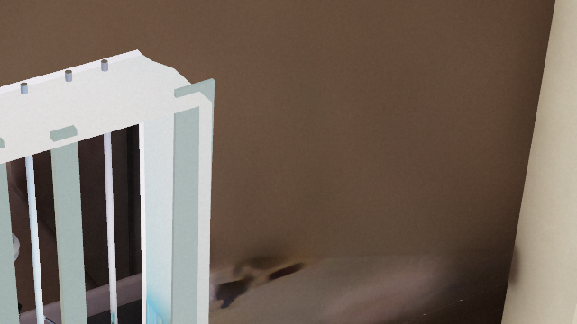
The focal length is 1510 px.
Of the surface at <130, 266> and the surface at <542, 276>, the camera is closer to the surface at <542, 276>.
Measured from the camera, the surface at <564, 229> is 12.9 feet away.
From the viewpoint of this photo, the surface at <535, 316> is 13.6 feet away.
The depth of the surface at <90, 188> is 16.9 feet.
